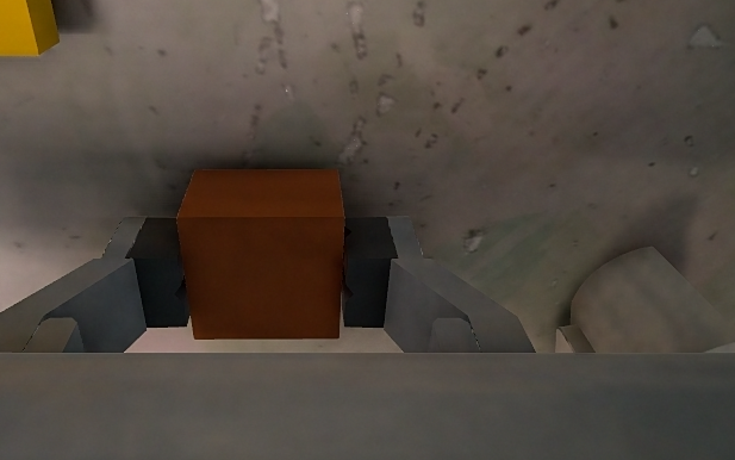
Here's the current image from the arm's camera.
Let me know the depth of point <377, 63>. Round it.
I'd estimate 11 cm.
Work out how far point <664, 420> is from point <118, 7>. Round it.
11 cm
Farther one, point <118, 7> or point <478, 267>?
Point <478, 267> is further away.
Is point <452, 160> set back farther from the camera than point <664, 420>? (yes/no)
yes
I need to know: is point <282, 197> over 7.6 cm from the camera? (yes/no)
yes
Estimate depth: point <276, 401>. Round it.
The camera is 6 cm from point <276, 401>.
